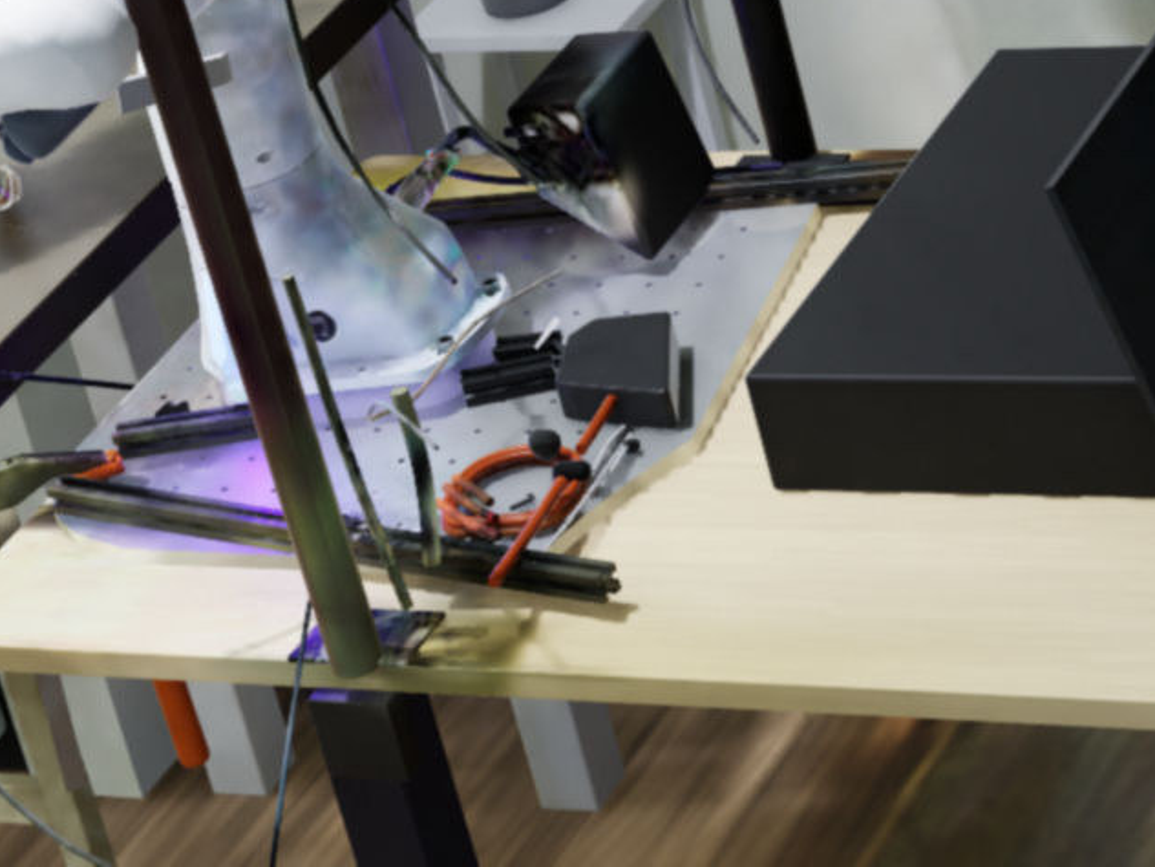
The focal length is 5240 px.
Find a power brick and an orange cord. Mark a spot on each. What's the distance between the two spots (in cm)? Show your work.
Power brick: pixel (585, 381), depth ≈ 350.6 cm
Orange cord: pixel (571, 463), depth ≈ 342.1 cm
Gap in the image plane ≈ 4.8 cm
Depth gap = 350.6 - 342.1 = 8.5 cm
Total distance = √(gap in the image plane² + depth gap²) = √(4.8² + 8.5²) = 9.8 cm
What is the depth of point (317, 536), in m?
3.265
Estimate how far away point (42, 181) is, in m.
3.898
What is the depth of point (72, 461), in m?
3.604
